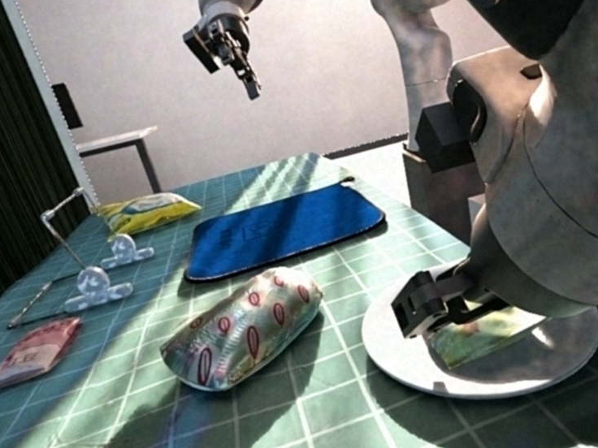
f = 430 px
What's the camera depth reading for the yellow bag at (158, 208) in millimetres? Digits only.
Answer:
885
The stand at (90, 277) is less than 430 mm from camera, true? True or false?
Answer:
False
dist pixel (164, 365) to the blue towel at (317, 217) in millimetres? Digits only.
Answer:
351
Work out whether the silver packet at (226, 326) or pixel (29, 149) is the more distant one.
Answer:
pixel (29, 149)
